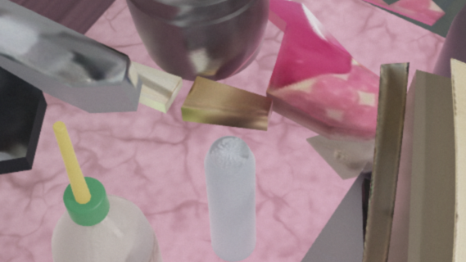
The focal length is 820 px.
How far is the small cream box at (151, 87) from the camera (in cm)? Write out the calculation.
Actual span ~ 5.1 cm
Edges: (146, 105), (158, 69)
Apparent span = sqrt((158 - 146)**2 + (105 - 69)**2) = 38 px
Depth = focal length * actual span / apparent span = 820 * 5.1 / 38 = 110.1 cm
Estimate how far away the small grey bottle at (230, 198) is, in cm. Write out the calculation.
Actual span ~ 5.1 cm
Edges: (207, 199), (255, 198)
Apparent span = sqrt((255 - 207)**2 + (199 - 198)**2) = 48 px
Depth = focal length * actual span / apparent span = 820 * 5.1 / 48 = 87.1 cm
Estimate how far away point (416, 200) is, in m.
0.719
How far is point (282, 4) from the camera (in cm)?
112.7
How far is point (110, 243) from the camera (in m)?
0.723
